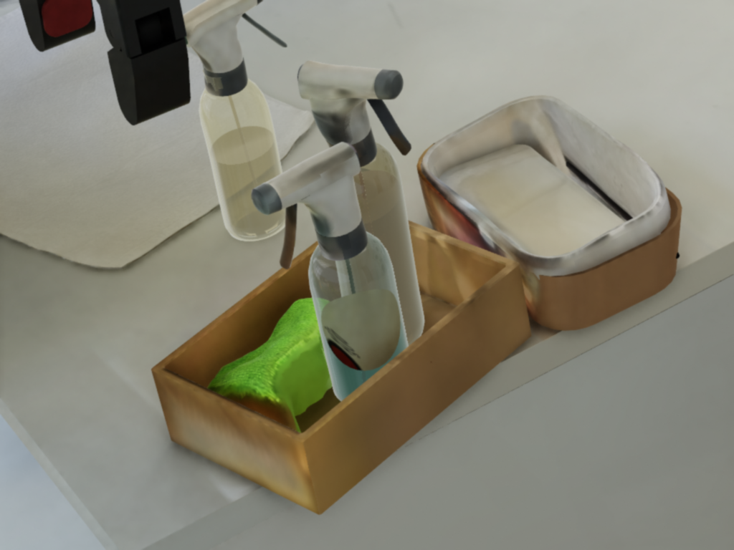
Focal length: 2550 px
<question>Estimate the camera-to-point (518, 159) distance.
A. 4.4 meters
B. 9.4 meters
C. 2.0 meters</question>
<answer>C</answer>
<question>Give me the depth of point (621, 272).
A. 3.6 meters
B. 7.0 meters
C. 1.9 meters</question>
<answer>C</answer>
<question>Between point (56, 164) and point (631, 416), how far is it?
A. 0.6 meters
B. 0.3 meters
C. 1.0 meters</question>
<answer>A</answer>
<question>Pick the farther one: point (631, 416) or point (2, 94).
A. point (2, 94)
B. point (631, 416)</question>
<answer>A</answer>
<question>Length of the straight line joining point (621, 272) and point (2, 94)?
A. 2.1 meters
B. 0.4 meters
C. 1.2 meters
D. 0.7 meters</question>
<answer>D</answer>
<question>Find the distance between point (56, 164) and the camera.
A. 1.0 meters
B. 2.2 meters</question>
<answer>B</answer>
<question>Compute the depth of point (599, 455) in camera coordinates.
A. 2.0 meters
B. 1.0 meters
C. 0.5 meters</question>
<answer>A</answer>
